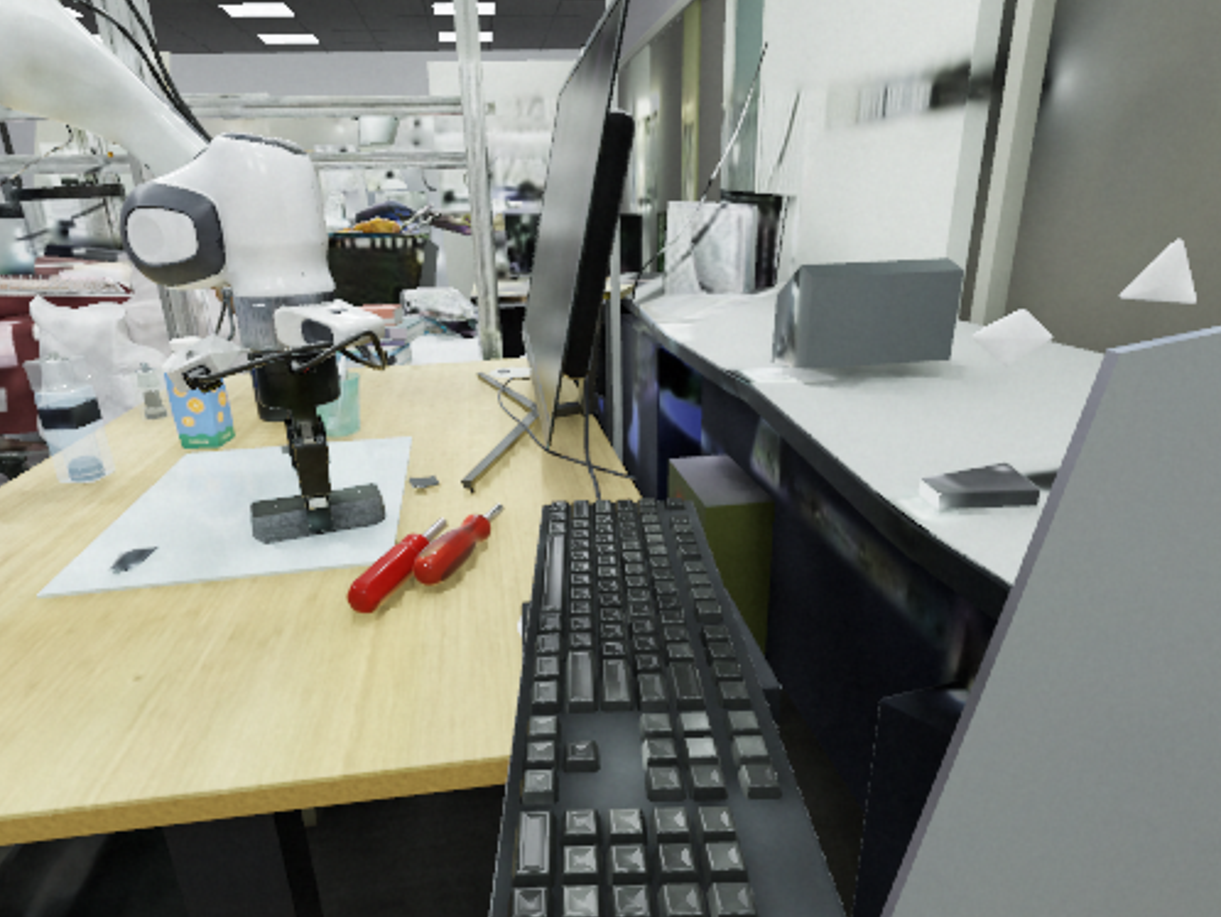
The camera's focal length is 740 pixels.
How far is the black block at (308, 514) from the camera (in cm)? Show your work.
Actual size ≈ 12.6 cm
Opposite edges: (250, 524), (384, 503)
Size in the image = √((384 - 250)² + (524 - 503)²) = 136 px
Distance from the camera = focal length · actual size / size in the image = 740 · 12.6 / 136 = 68.6 cm
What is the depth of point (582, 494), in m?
0.832
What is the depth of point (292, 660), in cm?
54.1
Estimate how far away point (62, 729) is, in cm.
47.6
